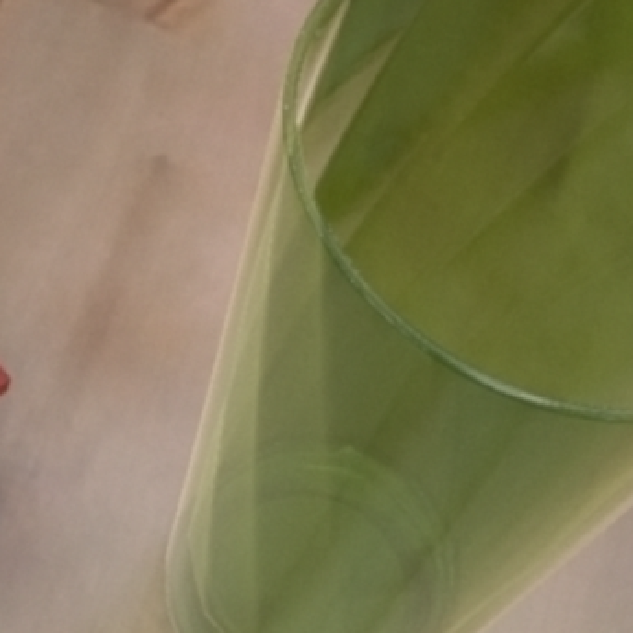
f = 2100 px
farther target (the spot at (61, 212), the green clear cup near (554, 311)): spot at (61, 212)
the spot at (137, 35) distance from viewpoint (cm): 49.6
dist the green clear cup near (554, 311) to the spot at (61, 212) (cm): 13.2
